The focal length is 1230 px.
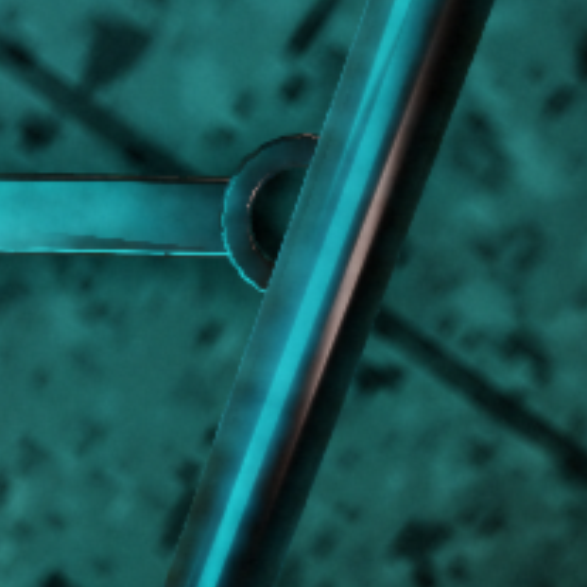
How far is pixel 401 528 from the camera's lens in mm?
222

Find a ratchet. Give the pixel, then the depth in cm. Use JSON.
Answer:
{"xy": [412, 69], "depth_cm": 12.4}

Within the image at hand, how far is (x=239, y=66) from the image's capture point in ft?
0.697

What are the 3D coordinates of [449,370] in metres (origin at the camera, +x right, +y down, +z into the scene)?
(0.027, 0.014, 0.219)

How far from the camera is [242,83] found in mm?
213

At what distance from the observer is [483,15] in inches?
4.98

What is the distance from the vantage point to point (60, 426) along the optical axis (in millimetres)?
218

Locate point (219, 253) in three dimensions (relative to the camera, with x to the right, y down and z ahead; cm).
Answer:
(-1.3, -0.6, 20.9)

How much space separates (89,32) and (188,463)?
0.250 ft

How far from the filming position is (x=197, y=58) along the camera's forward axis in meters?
0.212

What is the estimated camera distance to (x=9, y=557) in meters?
0.221

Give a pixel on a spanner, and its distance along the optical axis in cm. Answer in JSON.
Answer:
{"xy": [35, 205], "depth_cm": 20.7}

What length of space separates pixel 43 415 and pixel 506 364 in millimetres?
83

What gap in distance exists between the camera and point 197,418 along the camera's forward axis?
0.219 meters
